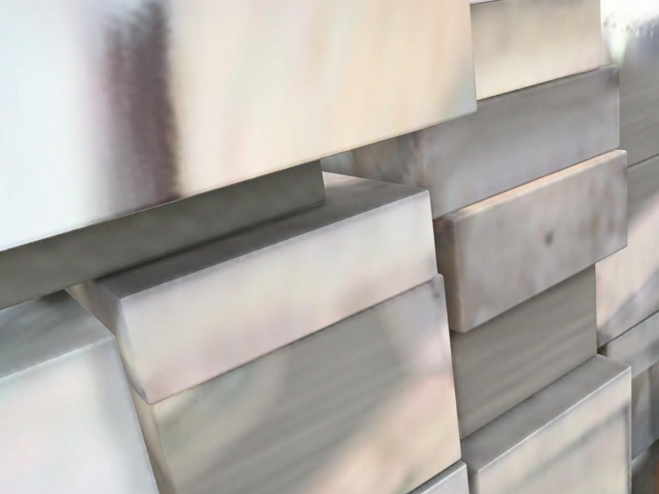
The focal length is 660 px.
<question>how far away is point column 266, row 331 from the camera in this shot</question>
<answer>142 millimeters.</answer>
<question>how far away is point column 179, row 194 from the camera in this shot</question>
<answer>103 millimeters.</answer>
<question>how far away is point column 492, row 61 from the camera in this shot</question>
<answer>176 millimeters.</answer>
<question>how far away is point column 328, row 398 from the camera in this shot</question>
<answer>157 millimeters.</answer>
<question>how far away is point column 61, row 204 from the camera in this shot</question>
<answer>93 millimeters.</answer>
